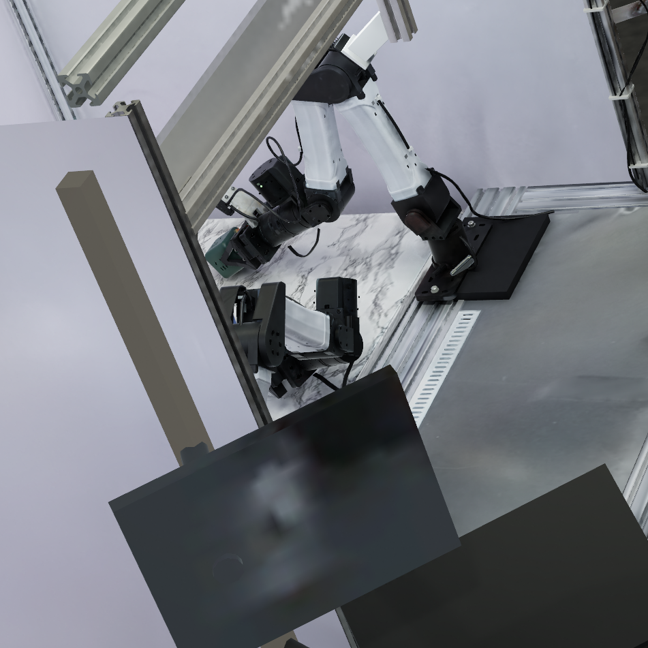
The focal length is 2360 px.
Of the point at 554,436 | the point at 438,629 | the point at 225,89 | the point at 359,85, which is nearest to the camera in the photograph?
the point at 438,629

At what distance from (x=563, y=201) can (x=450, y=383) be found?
0.475 metres

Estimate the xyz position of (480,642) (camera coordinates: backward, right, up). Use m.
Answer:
(-2.516, 0.166, -0.339)

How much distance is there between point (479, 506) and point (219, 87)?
80.5cm

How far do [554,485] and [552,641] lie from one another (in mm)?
776

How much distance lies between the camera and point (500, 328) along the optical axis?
3622 mm

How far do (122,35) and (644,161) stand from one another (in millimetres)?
1481

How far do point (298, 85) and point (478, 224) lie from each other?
3.669ft

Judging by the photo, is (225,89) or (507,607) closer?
(507,607)

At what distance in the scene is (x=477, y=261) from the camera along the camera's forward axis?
3.736 meters

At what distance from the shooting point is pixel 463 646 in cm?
251.6

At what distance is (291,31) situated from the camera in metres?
2.904

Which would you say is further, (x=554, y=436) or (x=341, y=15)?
(x=554, y=436)

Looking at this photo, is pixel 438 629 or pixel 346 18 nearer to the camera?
pixel 438 629

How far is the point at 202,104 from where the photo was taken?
9.041ft

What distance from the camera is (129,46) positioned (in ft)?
8.242

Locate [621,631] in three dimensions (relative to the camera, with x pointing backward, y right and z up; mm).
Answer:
(-2500, 314, -326)

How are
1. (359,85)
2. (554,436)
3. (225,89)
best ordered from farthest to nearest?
(359,85)
(554,436)
(225,89)

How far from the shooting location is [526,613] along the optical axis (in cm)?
252.7

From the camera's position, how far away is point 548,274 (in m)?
3.700

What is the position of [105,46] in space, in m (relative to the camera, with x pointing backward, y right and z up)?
(-2.466, -0.228, 0.290)

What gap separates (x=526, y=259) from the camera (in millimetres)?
3739

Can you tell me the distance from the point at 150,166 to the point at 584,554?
62.6 cm
